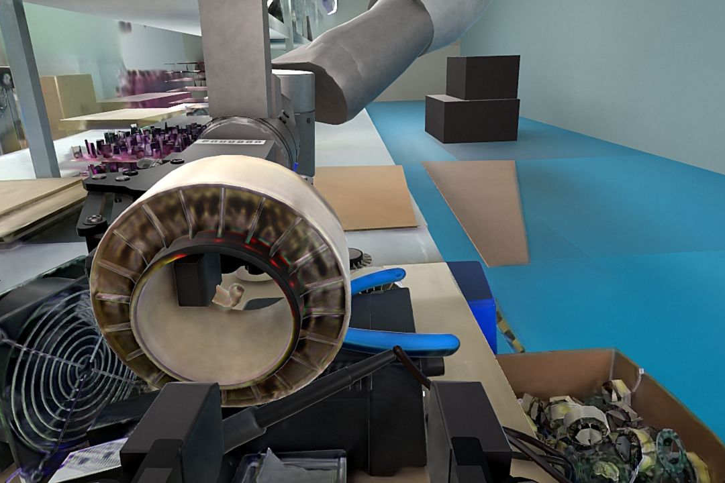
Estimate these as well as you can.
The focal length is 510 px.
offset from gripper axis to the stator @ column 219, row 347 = 3.4 centimeters to the left and 1.7 centimeters down
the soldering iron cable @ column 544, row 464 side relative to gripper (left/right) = right
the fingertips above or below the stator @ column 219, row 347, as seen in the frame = below
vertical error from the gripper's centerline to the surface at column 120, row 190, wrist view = 1.7 centimeters up
